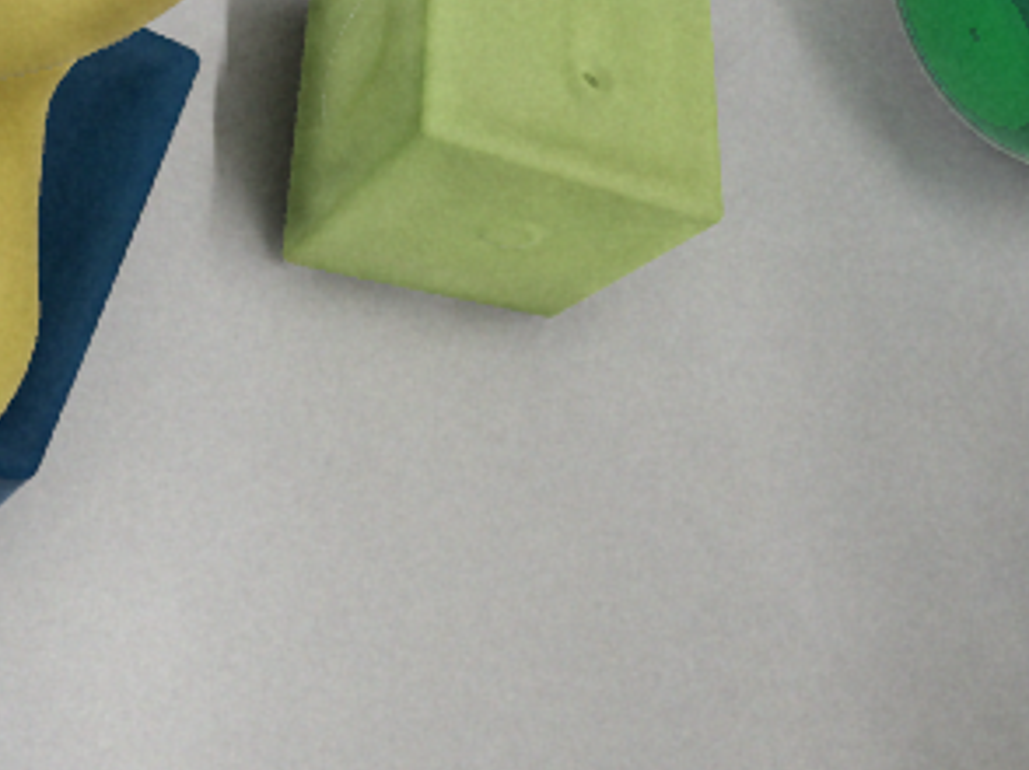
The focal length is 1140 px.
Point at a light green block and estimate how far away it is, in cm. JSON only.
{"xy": [561, 22], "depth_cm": 17.9}
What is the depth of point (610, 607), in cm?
20.9
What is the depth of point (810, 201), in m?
0.286
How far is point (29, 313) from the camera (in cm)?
8.8
